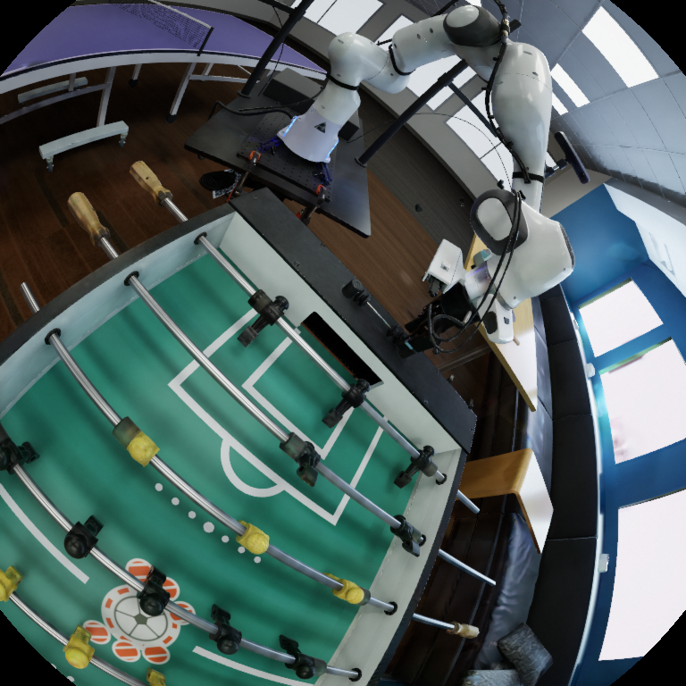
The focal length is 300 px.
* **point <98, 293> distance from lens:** 310 mm.
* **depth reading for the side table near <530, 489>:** 1190 mm.
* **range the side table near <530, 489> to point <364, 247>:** 2014 mm.
